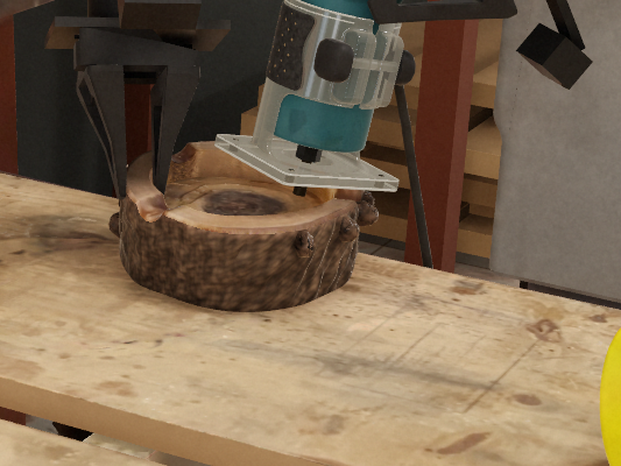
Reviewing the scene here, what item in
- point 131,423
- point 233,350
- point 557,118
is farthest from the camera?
point 557,118

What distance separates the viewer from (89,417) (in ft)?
3.394

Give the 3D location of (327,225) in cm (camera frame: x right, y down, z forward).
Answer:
(1.0, -0.4, 117.0)

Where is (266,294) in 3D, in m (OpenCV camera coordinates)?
(-0.025, 0.035, 1.155)

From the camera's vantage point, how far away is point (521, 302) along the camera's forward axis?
1202 mm

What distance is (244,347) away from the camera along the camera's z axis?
1.109 metres

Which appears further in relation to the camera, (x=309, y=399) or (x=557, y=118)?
(x=557, y=118)

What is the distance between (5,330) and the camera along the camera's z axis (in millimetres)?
1109

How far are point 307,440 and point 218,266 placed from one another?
173 millimetres

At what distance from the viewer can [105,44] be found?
117.0 centimetres

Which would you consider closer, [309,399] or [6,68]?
[309,399]

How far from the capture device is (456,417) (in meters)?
1.042

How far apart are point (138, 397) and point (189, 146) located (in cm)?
26.8

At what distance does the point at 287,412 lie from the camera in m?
1.034

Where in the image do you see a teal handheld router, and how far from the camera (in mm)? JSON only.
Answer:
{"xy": [333, 68], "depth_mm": 1131}

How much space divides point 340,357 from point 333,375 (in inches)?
1.02

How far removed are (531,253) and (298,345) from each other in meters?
0.530

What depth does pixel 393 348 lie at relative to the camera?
1122mm
